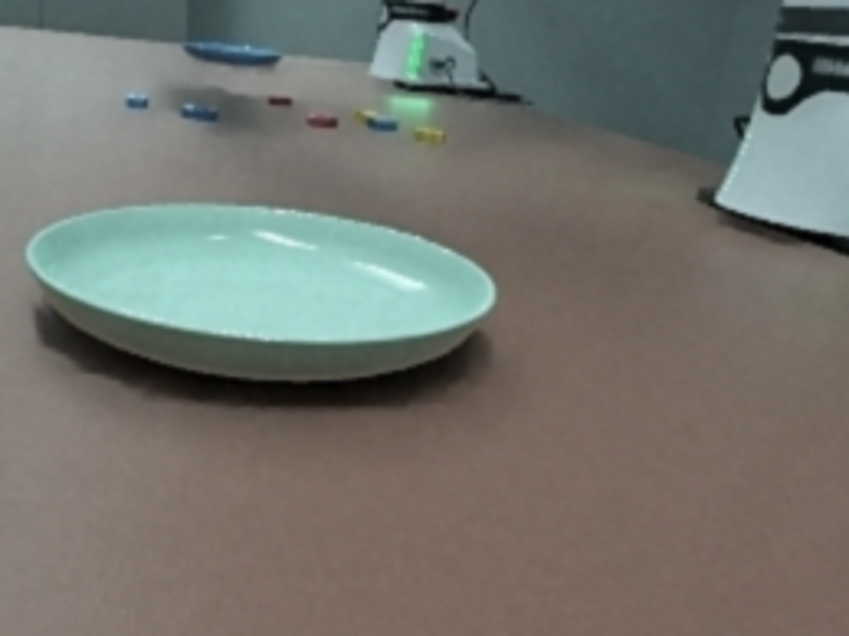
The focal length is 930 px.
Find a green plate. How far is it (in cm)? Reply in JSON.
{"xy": [191, 257], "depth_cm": 46.3}
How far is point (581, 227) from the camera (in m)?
0.691
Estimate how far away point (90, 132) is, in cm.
84.4
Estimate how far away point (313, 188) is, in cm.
71.5
